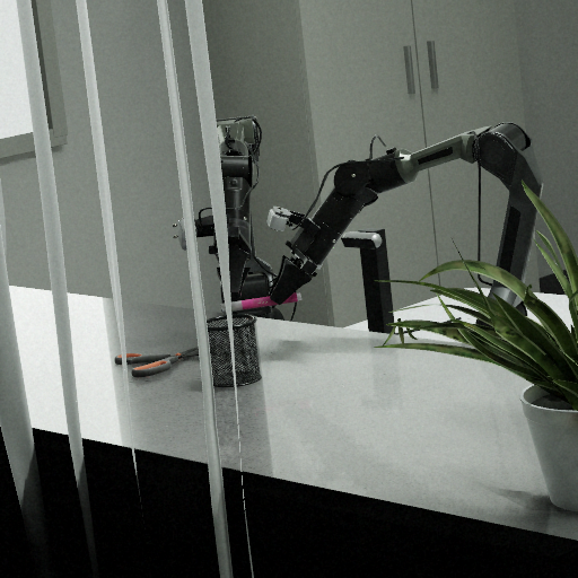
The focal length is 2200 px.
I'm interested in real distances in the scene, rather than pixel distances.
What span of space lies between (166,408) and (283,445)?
13.09 inches

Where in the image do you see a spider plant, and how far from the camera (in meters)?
[541,356], 2.575 meters

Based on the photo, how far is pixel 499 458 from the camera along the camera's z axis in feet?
9.407

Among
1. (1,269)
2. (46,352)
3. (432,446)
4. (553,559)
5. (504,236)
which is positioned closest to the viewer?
(553,559)

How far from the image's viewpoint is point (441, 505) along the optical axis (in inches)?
106.31

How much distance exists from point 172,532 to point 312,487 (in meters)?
0.268

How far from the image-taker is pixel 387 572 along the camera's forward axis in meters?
2.800

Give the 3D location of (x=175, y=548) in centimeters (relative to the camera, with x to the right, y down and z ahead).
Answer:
(-16.1, 36.9, 312.9)

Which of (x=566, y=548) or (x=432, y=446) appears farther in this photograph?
(x=432, y=446)

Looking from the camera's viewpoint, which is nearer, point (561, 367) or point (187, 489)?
point (561, 367)

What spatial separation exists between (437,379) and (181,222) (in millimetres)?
540

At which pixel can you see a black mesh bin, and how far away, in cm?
(253, 376), 341.9 cm

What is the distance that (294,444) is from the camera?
3.048m

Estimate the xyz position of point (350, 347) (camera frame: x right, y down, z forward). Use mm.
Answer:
(100, 95, 3585)

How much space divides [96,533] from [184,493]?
244 millimetres

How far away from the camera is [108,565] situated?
3.264 meters

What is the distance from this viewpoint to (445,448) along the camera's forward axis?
9.652 ft

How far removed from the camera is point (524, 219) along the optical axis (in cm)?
344.9

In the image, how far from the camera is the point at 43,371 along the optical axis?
365.7 cm
